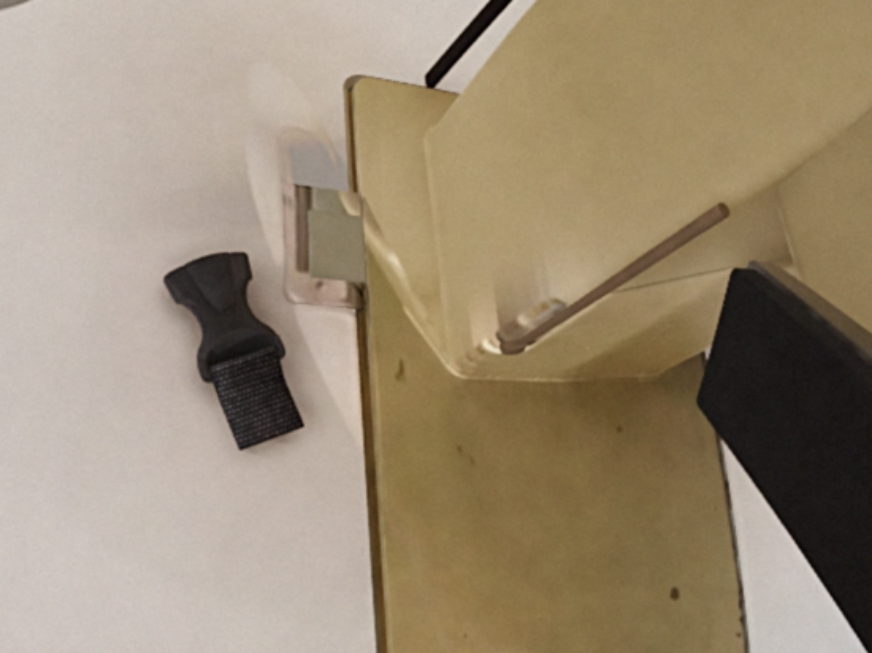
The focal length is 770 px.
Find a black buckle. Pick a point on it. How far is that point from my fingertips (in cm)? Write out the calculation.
Where the fingertips would meet: at (323, 315), depth ≈ 8.6 cm
Black buckle: at (238, 352), depth ≈ 26.4 cm
Ahead = object depth - fingertip depth = 26.4 - 8.6 = 17.8 cm
Right of the fingertips ≈ -3.9 cm
Down from the fingertips ≈ 2.2 cm
Straight-line distance = √(ahead² + right² + down²) = √(17.8² + (-3.9)² + 2.2²) = 18.4 cm
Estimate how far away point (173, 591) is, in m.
0.228
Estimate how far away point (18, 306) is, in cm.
24.8
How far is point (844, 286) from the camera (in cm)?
15.1
